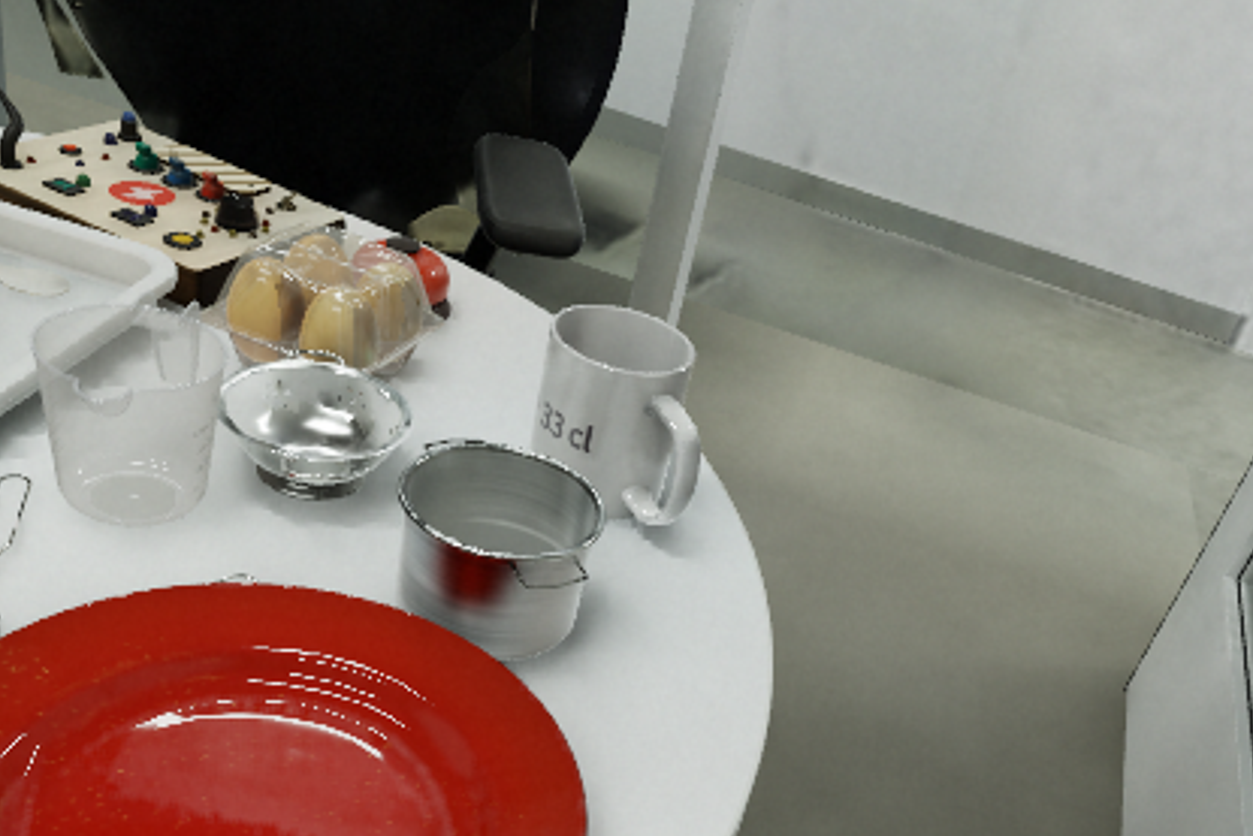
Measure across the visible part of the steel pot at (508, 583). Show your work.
Real span ≈ 9.1 cm
Opposite edges: (402, 518), (588, 578)
Span in the image = √((588 - 402)² + (578 - 518)²) = 195 px
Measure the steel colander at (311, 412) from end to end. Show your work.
Real span ≈ 7.9 cm
Opposite edges: (256, 471), (353, 368)
Span in the image = √((353 - 256)² + (471 - 368)²) = 141 px
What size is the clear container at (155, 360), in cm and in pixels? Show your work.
Real span ≈ 10.8 cm
Opposite edges: (121, 305), (162, 523)
Span in the image = √((162 - 121)² + (523 - 305)²) = 222 px
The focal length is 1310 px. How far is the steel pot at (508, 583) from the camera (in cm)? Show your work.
Depth = focal length · real span / span in the image = 1310 · 9.1 / 195 = 61.1 cm
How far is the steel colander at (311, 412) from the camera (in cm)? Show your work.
Depth = focal length · real span / span in the image = 1310 · 7.9 / 141 = 73.4 cm
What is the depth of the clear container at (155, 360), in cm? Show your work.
Depth = focal length · real span / span in the image = 1310 · 10.8 / 222 = 63.7 cm
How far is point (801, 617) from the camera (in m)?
2.01
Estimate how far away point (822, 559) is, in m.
2.16
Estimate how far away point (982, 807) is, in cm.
176.8
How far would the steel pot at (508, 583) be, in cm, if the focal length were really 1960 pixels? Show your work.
Depth = focal length · real span / span in the image = 1960 · 9.1 / 195 = 91.5 cm
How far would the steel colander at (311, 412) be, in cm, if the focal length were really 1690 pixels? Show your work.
Depth = focal length · real span / span in the image = 1690 · 7.9 / 141 = 94.7 cm
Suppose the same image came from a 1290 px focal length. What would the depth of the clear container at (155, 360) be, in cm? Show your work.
Depth = focal length · real span / span in the image = 1290 · 10.8 / 222 = 62.8 cm
